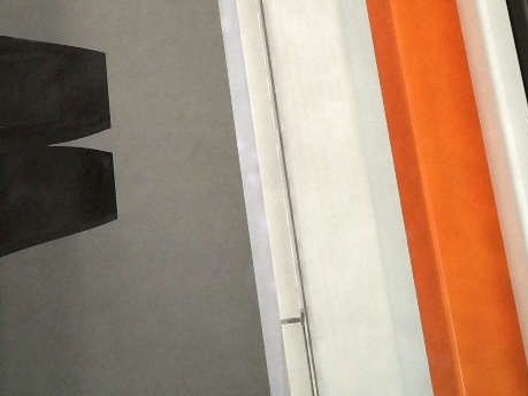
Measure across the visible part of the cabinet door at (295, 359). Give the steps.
True span ~ 1.3 cm
Endpoints: (283, 360), (308, 358)
Span in the image = sqrt((308 - 283)**2 + (360 - 358)**2) = 25 px
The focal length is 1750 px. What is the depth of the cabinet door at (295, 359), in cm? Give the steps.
Depth = focal length * true span / span in the image = 1750 * 1.3 / 25 = 91.0 cm
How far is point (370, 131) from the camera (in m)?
0.635
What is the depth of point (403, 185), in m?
0.563
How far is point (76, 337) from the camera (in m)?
1.515
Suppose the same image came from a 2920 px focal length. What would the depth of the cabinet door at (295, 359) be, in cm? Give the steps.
Depth = focal length * true span / span in the image = 2920 * 1.3 / 25 = 151.8 cm
